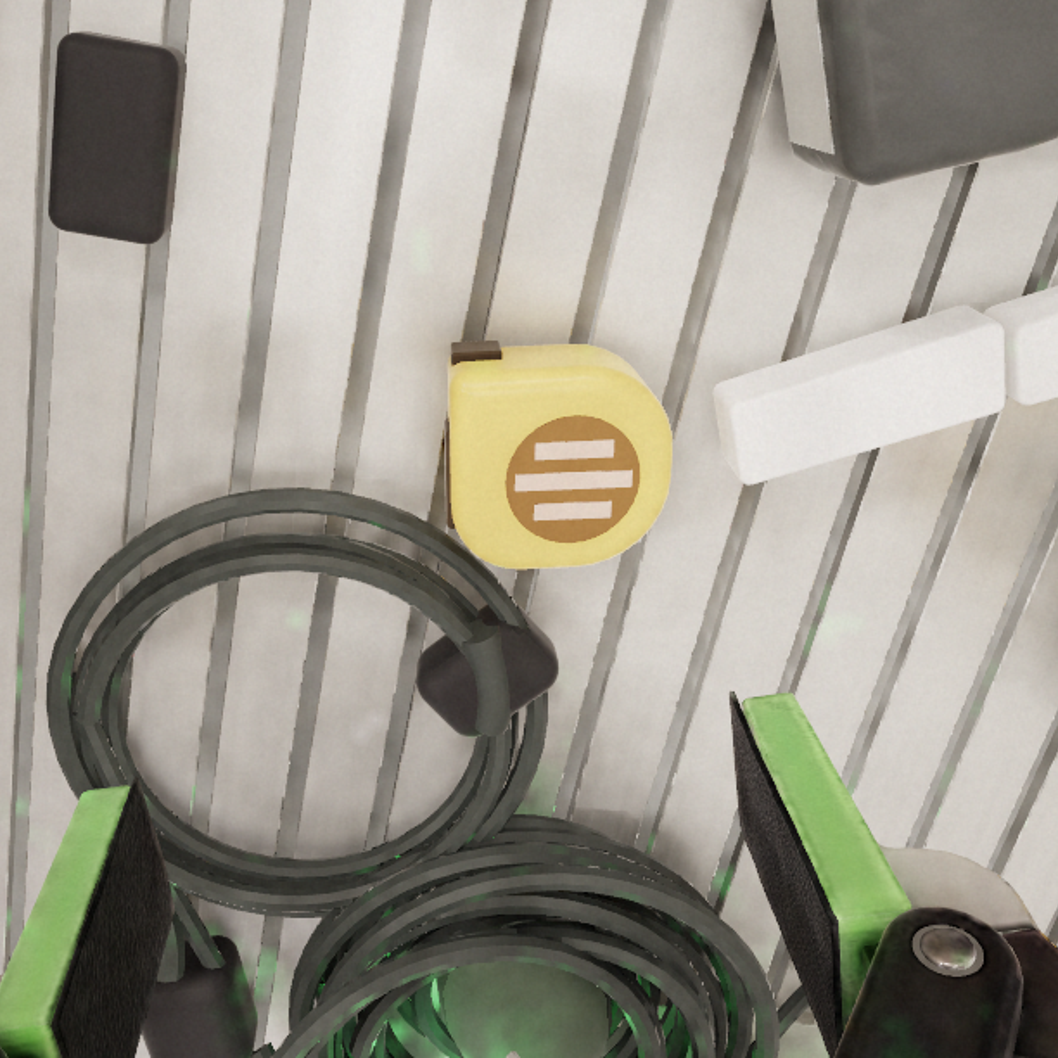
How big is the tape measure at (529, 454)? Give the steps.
Real span ≈ 5.9 cm
Opposite edges: (444, 454), (672, 454)
Span in the image = 672 - 444 = 228 px
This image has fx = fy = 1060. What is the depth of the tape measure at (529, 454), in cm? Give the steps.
Distance = focal length · real span / span in the image = 1060 · 5.9 / 228 = 27.4 cm
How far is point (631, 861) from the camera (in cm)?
33.9
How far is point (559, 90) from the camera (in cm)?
27.5
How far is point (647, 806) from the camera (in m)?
0.360
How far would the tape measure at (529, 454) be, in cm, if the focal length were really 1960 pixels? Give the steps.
Distance = focal length · real span / span in the image = 1960 · 5.9 / 228 = 50.7 cm
